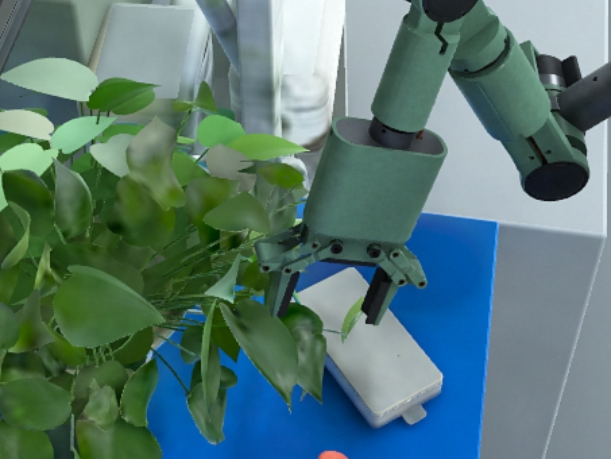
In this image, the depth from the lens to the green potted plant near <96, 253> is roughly 1.19 m.
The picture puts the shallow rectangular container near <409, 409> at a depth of 1.33 m.
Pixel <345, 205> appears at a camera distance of 1.02 m.
